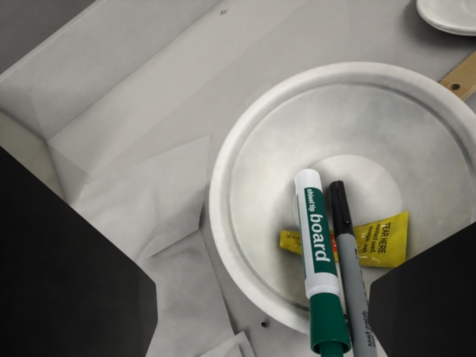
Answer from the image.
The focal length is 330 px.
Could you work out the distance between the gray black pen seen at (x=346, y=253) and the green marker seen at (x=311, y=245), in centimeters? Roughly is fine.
2 cm

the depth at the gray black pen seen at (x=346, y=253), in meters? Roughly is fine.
0.18 m

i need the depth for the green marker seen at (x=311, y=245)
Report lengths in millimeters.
184 mm

